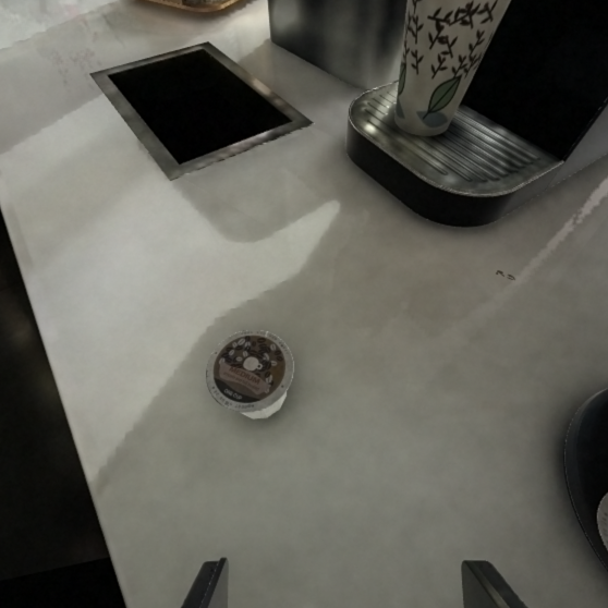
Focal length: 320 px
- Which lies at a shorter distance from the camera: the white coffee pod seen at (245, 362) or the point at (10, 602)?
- the white coffee pod seen at (245, 362)
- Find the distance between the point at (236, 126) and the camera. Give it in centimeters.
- 74.2 cm
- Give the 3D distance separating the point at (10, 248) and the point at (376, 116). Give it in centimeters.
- 179.3 cm
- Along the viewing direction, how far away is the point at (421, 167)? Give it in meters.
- 0.295 m
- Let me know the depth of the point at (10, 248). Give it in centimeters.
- 148.1 cm
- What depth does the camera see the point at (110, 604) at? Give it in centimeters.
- 50.4 cm
